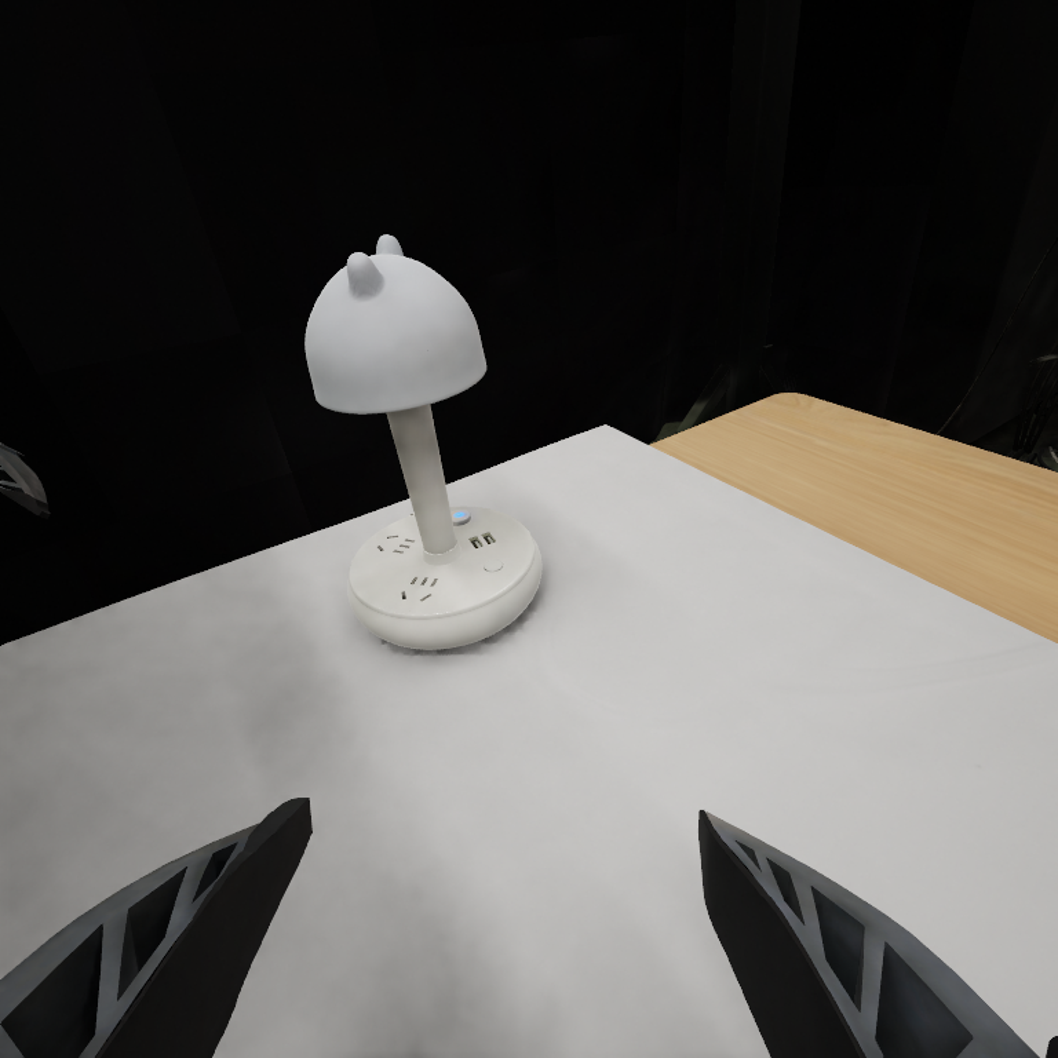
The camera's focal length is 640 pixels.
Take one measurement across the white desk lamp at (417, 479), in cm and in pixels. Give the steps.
Real size ≈ 20.1 cm
Endpoints: (355, 253), (463, 645)
Size in the image = √((463 − 355)² + (645 − 253)²) = 407 px
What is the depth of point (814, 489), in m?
0.51
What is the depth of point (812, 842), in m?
0.25
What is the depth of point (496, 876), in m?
0.25
